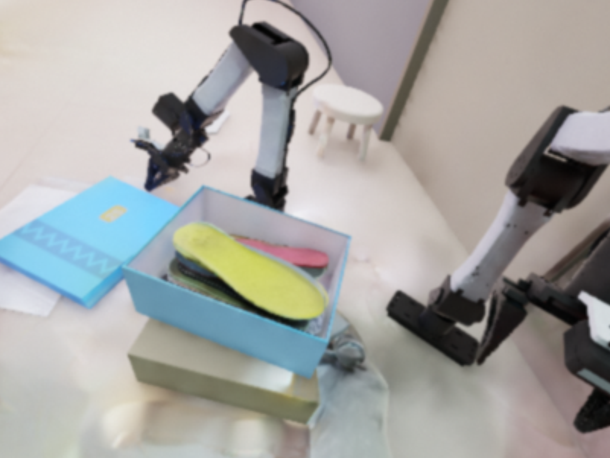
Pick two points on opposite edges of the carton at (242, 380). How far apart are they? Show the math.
True span ≈ 28.5 cm
Opposite edges: (130, 345), (320, 404)
Span in pixels = √((320 − 130)² + (404 − 345)²) = 199 px
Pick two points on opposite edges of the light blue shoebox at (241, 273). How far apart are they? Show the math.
True span ≈ 30.0 cm
Opposite edges: (150, 238), (335, 309)
Span in pixels = √((335 − 150)² + (309 − 238)²) = 198 px
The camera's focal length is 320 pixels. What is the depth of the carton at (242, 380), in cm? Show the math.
Distance = focal length × true span ÷ span in pixels = 320 × 28.5 ÷ 199 = 45.8 cm
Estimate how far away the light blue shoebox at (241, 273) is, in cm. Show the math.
Distance = focal length × true span ÷ span in pixels = 320 × 30.0 ÷ 198 = 48.5 cm
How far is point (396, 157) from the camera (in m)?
1.30
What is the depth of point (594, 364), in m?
0.20
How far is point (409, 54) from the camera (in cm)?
116.8
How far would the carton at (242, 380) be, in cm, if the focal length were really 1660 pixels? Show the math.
Distance = focal length × true span ÷ span in pixels = 1660 × 28.5 ÷ 199 = 237.7 cm
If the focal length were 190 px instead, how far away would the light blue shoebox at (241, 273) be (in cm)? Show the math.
Distance = focal length × true span ÷ span in pixels = 190 × 30.0 ÷ 198 = 28.8 cm
